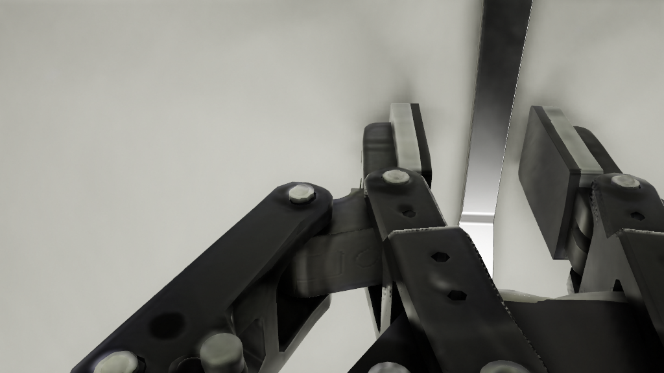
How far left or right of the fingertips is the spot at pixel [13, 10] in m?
Left by 0.115 m.
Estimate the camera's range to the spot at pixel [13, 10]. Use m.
Approx. 0.158 m.
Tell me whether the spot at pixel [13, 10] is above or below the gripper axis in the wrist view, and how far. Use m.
Up by 0.031 m.
